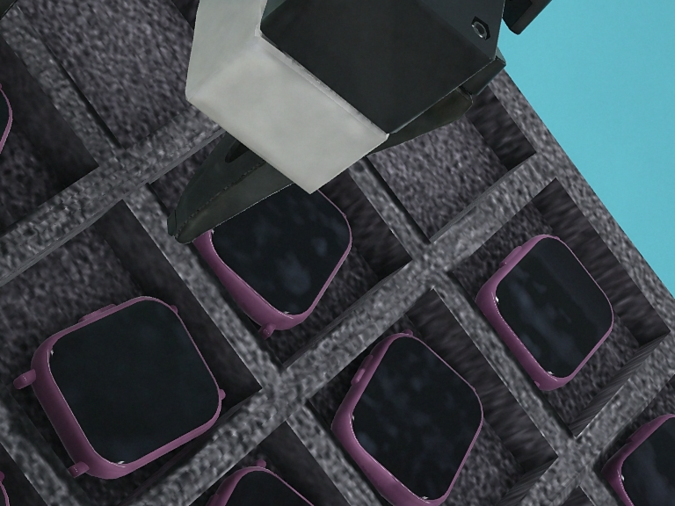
Query: Given the spot at (430, 327) and the watch near (119, 422), return the one closer to the camera.
Result: watch near (119, 422)
Query: Let me know the depth of the spot at (94, 120). In centimeters, please. Just the number.
Result: 46.5
Query: What's the camera's distance to the spot at (145, 372) in centimeters? Just the number.
Result: 44.5
Query: If I'm looking through this camera, how far away is the spot at (30, 229) in centimeters? Just the number.
Result: 44.1
Query: What depth would a depth sensor at the camera report for the spot at (51, 427) in centimeters? Just the number.
Result: 44.2
Query: What's the depth to the spot at (161, 78) in centimeters? Just the number.
Result: 50.4
Query: Compute the depth of the spot at (289, 265) in camera coordinates. In centimeters, please. Just the number.
Result: 48.7
